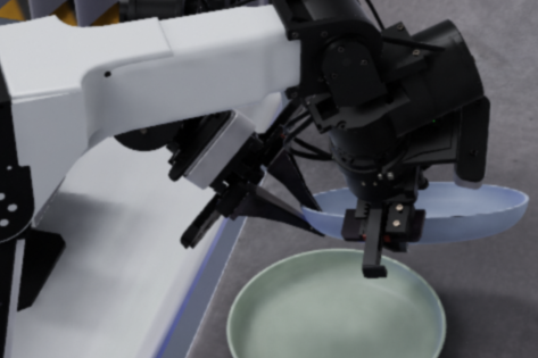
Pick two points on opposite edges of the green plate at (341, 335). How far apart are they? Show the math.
True size ≈ 19.8 cm
Edges: (226, 330), (445, 330)
Size in pixels = 445 − 226 = 219 px
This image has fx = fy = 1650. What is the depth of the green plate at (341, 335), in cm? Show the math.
Depth = focal length × true size / size in pixels = 1650 × 19.8 / 219 = 149.2 cm
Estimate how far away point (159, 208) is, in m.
1.633
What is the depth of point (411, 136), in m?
1.211
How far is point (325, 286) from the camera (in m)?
1.549
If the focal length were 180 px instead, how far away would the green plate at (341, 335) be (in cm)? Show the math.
Depth = focal length × true size / size in pixels = 180 × 19.8 / 219 = 16.3 cm
